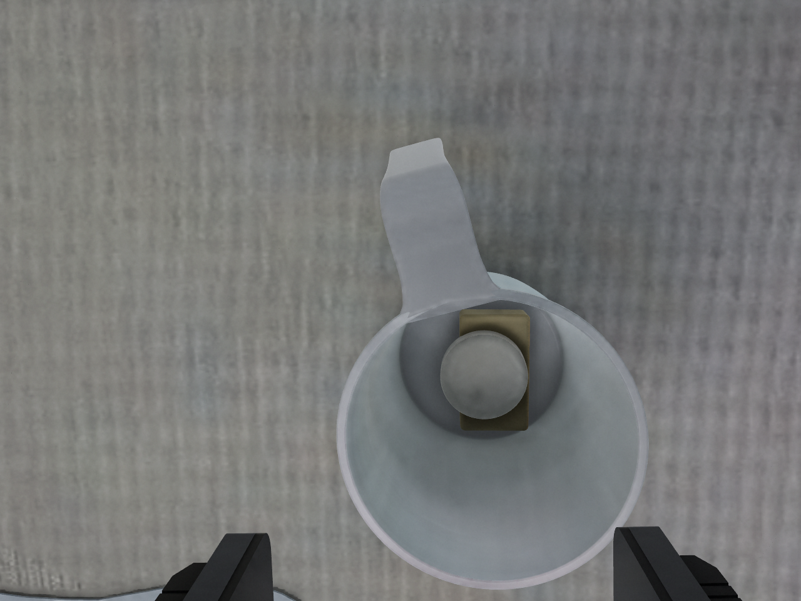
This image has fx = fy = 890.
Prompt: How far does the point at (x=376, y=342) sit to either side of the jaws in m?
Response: left 0.016

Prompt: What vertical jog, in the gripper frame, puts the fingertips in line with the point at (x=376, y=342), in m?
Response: up 0.029

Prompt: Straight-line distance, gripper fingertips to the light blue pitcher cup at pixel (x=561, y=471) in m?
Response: 0.134

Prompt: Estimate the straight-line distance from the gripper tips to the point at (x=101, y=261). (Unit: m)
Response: 0.230

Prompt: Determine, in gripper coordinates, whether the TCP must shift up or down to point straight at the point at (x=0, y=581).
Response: down

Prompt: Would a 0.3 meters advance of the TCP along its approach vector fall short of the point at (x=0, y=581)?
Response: No.

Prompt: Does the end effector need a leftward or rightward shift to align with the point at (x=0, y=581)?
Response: left

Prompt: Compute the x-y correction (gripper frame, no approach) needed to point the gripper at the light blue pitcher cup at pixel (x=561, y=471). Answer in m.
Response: right 0.038, then down 0.020

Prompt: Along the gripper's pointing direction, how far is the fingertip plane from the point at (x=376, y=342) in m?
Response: 0.078

